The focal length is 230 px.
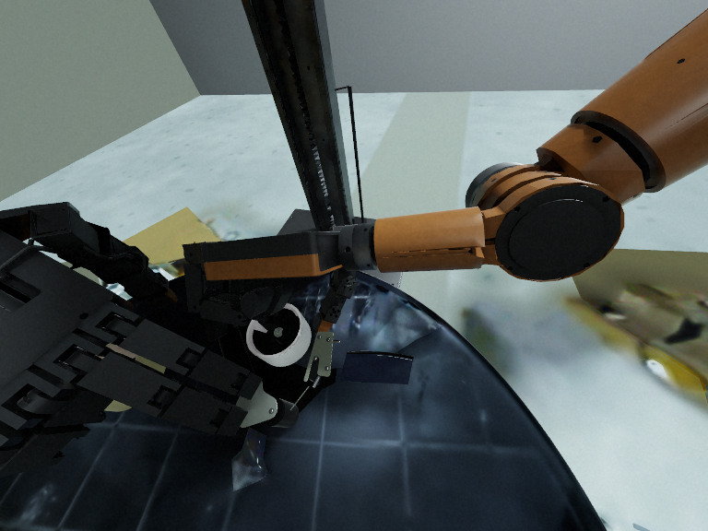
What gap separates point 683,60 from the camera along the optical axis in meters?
0.137

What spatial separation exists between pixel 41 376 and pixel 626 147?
43.7 cm

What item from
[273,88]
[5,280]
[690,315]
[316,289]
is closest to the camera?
[5,280]

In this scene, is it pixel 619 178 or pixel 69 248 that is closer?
pixel 619 178

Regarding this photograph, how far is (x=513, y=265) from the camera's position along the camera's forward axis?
0.593 ft

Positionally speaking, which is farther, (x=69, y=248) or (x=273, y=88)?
(x=273, y=88)

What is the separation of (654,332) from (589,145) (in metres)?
1.371

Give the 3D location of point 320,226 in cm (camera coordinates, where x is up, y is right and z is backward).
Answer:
(14.6, -12.6, -84.5)

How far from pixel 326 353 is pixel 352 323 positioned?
91 millimetres

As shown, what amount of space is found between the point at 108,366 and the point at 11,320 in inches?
2.91

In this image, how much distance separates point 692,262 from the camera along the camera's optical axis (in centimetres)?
110.4

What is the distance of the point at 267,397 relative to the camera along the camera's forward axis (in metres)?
0.268

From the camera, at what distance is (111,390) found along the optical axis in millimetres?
170

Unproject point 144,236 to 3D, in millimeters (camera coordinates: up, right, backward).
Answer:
(202, -1456, -1571)

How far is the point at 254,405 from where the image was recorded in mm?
265

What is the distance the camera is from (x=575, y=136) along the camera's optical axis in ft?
0.558

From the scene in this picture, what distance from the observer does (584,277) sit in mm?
1115

